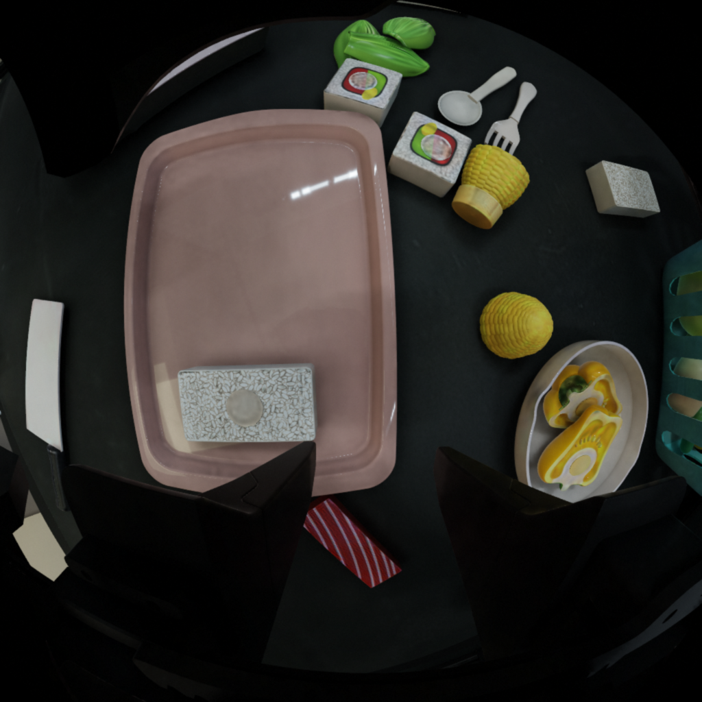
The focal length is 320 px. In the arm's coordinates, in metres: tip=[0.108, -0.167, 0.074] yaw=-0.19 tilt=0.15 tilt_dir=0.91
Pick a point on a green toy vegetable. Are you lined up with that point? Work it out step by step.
Green toy vegetable: at (420, 29)
Spot straight below the gripper: (360, 413)
Error right in the picture ≈ 0.029 m
Error up in the picture ≈ 0.259 m
Picture right, in the arm's axes = (cos(yaw), sin(yaw)) = (cos(-0.19), sin(-0.19)) = (0.982, -0.189)
Picture up, in the arm's axes = (-sin(yaw), cos(yaw)) = (0.189, 0.982)
Move = error right × picture right + error up × picture up = 0.029 × (0.982, -0.189) + 0.259 × (0.189, 0.982) = (0.077, 0.249) m
Target = tip + move = (0.108, -0.167) + (0.077, 0.249) = (0.185, 0.082) m
Length of the move = √(0.077² + 0.249²) = 0.261 m
Lined up (within 0.02 m)? 0.261 ≥ 0.02, so no
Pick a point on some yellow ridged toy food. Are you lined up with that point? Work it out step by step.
Yellow ridged toy food: at (502, 328)
Spot straight below the gripper: (360, 413)
Error right in the picture ≈ 0.070 m
Error up in the picture ≈ 0.051 m
Picture right, in the arm's axes = (cos(yaw), sin(yaw)) = (cos(-0.19), sin(-0.19)) = (0.982, -0.189)
Picture up, in the arm's axes = (-sin(yaw), cos(yaw)) = (0.189, 0.982)
Move = error right × picture right + error up × picture up = 0.070 × (0.982, -0.189) + 0.051 × (0.189, 0.982) = (0.078, 0.037) m
Target = tip + move = (0.108, -0.167) + (0.078, 0.037) = (0.186, -0.130) m
Length of the move = √(0.078² + 0.037²) = 0.086 m
Lined up (within 0.02 m)? 0.086 ≥ 0.02, so no
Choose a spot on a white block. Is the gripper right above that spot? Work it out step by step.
White block: at (422, 148)
Spot straight below the gripper: (360, 413)
Error right in the picture ≈ 0.025 m
Error up in the picture ≈ 0.145 m
Picture right, in the arm's axes = (cos(yaw), sin(yaw)) = (cos(-0.19), sin(-0.19)) = (0.982, -0.189)
Picture up, in the arm's axes = (-sin(yaw), cos(yaw)) = (0.189, 0.982)
Move = error right × picture right + error up × picture up = 0.025 × (0.982, -0.189) + 0.145 × (0.189, 0.982) = (0.052, 0.138) m
Target = tip + move = (0.108, -0.167) + (0.052, 0.138) = (0.160, -0.029) m
Length of the move = √(0.052² + 0.138²) = 0.147 m
Lined up (within 0.02 m)? 0.147 ≥ 0.02, so no
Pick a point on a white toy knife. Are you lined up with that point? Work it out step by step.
White toy knife: at (42, 343)
Spot straight below the gripper: (360, 413)
Error right in the picture ≈ -0.226 m
Error up in the picture ≈ 0.029 m
Picture right, in the arm's axes = (cos(yaw), sin(yaw)) = (cos(-0.19), sin(-0.19)) = (0.982, -0.189)
Picture up, in the arm's axes = (-sin(yaw), cos(yaw)) = (0.189, 0.982)
Move = error right × picture right + error up × picture up = -0.226 × (0.982, -0.189) + 0.029 × (0.189, 0.982) = (-0.216, 0.071) m
Target = tip + move = (0.108, -0.167) + (-0.216, 0.071) = (-0.108, -0.096) m
Length of the move = √((-0.216)² + 0.071²) = 0.227 m
Lined up (within 0.02 m)? 0.227 ≥ 0.02, so no
